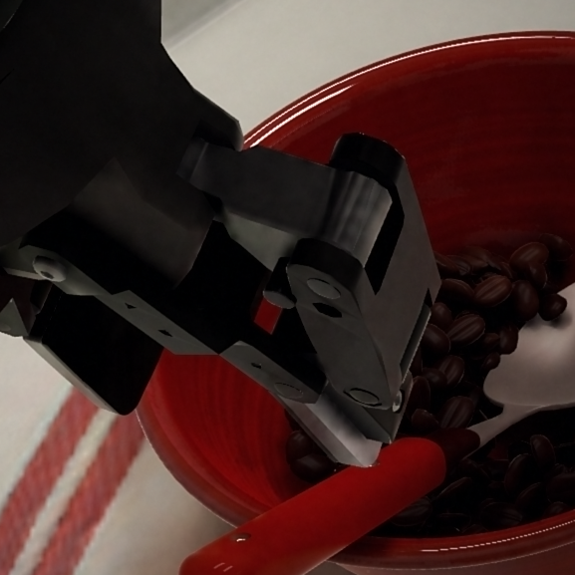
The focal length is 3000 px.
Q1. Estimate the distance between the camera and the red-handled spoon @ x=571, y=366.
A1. 0.724 metres

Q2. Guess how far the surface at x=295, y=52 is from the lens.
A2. 0.850 metres

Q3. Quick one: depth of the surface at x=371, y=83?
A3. 0.738 metres

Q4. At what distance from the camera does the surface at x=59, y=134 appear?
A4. 0.450 metres

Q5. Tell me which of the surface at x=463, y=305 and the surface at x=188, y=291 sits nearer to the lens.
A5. the surface at x=188, y=291

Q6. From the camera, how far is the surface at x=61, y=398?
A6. 0.757 metres

